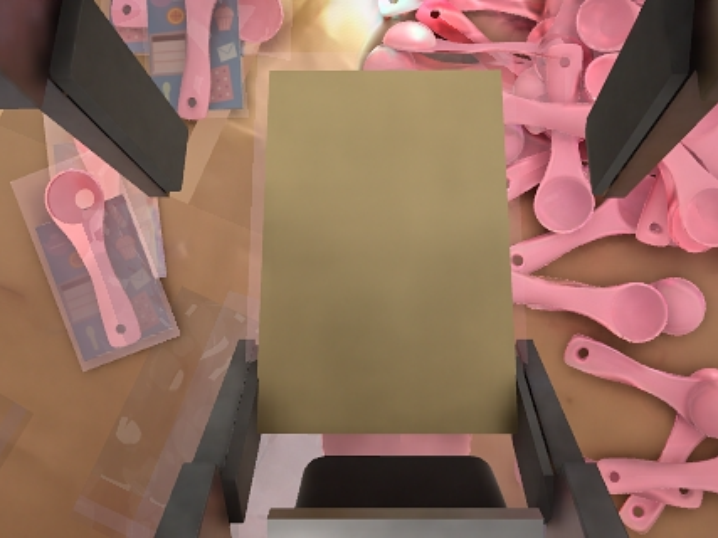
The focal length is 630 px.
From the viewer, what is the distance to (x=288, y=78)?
0.167 meters

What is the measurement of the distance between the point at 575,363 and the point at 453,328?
0.282m

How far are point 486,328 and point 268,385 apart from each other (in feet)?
0.175

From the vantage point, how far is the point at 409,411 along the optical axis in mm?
147

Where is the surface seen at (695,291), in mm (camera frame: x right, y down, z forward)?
(213, 14, 397)

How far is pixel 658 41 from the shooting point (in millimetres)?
85

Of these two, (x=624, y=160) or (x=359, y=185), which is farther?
(x=359, y=185)

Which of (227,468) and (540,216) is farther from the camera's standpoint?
(540,216)

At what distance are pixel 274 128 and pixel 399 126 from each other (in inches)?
1.26

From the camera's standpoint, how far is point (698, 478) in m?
0.384

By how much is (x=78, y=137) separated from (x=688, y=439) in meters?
0.410

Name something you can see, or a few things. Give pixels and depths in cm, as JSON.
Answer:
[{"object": "packaged pink spoon", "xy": [145, 209], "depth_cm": 41.2}]

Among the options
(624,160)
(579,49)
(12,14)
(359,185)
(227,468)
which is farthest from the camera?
(579,49)

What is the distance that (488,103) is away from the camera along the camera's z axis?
0.537 ft

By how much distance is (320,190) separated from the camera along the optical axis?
160 millimetres

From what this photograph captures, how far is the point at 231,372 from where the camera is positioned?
5.93 inches

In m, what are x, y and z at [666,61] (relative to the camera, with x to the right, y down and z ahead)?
(0.040, -0.027, 0.082)

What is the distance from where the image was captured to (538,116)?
0.387 metres
